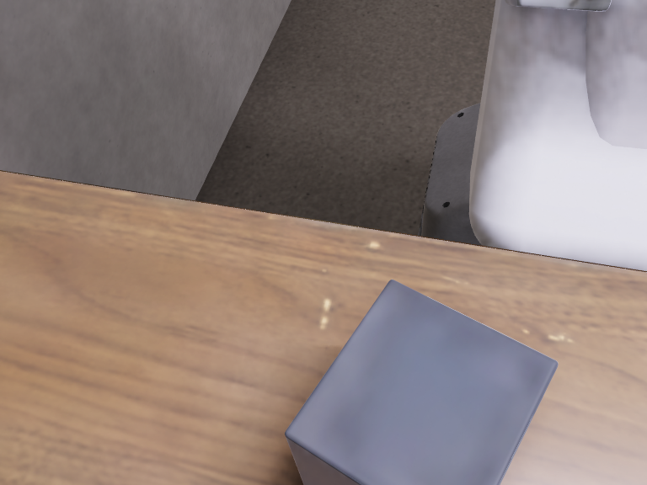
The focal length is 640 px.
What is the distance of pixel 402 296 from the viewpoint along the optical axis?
7.30 inches

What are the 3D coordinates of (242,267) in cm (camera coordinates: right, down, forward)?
(-3.3, 1.0, 25.7)

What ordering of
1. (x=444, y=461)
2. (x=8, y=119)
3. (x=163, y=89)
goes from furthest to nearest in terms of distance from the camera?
(x=163, y=89) > (x=8, y=119) > (x=444, y=461)

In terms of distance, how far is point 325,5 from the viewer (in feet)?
5.93

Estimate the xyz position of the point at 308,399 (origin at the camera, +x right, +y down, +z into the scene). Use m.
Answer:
(-0.004, 0.042, 0.170)

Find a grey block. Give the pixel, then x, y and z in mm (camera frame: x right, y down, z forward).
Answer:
[433, 364], at (30, 33, 173)

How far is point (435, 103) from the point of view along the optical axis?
5.061ft

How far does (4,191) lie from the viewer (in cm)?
29.1

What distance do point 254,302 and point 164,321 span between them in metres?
0.04

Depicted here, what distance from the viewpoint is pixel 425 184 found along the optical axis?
1399mm

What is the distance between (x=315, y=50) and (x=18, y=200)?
4.903ft

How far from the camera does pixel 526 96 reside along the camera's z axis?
47.8 centimetres

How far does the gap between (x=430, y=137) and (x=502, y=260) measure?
1.27 metres

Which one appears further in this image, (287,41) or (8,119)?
(287,41)

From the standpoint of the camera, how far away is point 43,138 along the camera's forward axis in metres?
0.90

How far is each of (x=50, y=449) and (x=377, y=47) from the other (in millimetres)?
1594

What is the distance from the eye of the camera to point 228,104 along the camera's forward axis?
4.973 ft
